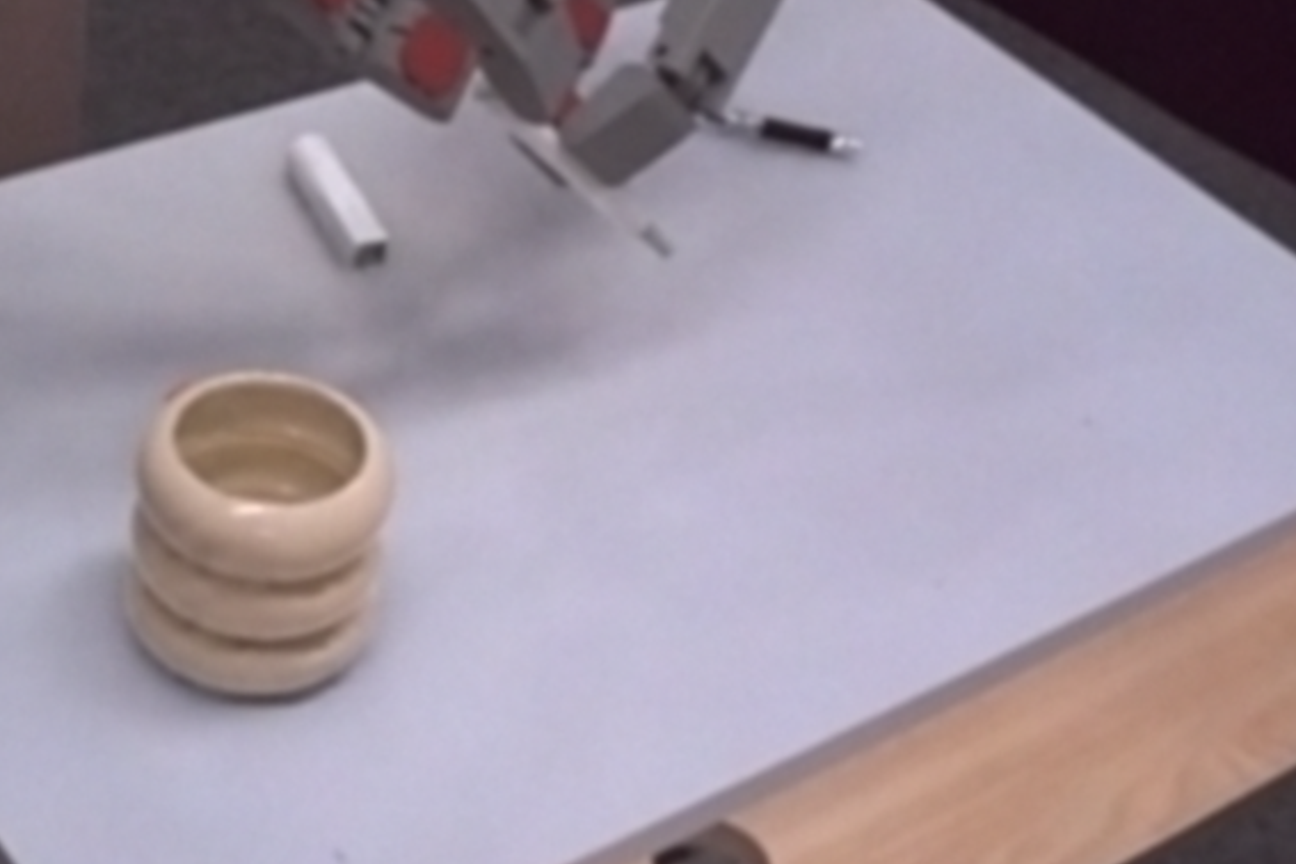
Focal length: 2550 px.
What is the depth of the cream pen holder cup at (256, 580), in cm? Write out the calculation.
Actual size ≈ 13.1 cm
Edges: (247, 692), (273, 375)
Size in pixels = sqrt((273 - 247)^2 + (692 - 375)^2) = 318 px
Distance from the camera = focal length * actual size / size in pixels = 2550 * 13.1 / 318 = 105.0 cm
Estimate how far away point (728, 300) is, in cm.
128.1
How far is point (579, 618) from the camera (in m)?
1.091
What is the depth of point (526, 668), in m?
1.064
